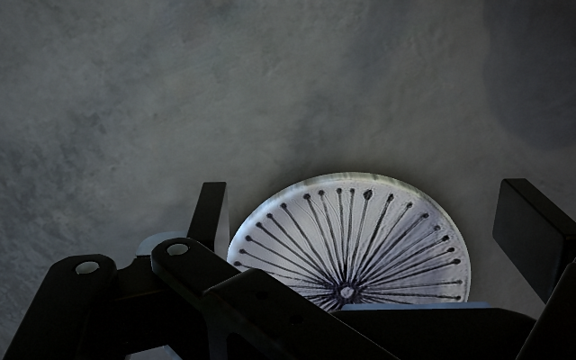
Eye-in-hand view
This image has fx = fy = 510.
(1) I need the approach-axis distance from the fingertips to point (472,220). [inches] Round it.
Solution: I'd say 1in.
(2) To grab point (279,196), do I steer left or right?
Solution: Easy: left.
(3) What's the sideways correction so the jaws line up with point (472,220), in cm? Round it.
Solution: 5cm to the right to line up with point (472,220).
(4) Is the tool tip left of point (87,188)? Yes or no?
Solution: no
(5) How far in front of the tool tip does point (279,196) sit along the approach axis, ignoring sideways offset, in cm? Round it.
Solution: 2cm ahead.
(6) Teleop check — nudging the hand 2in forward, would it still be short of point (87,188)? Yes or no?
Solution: no
